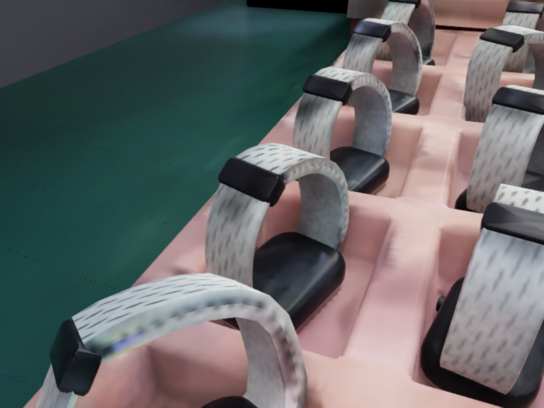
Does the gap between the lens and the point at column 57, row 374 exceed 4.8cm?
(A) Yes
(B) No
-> A
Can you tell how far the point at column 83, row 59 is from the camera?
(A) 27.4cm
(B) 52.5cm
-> B
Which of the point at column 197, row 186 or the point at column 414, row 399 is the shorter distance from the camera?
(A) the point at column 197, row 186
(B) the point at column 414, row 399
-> B
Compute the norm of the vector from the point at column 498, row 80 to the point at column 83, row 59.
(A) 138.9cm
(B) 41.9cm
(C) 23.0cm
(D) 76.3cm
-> B
